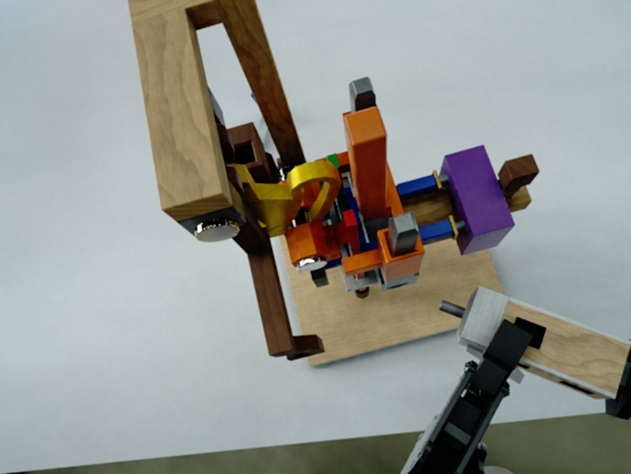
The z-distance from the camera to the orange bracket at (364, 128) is 185 millimetres.
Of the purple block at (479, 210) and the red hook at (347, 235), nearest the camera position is the red hook.
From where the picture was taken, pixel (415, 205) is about 313 millimetres away.
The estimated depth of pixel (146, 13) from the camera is 177 millimetres.
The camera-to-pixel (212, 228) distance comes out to 171 millimetres.
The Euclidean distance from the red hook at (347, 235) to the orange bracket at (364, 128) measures 71 millimetres.
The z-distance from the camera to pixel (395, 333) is 411 millimetres.
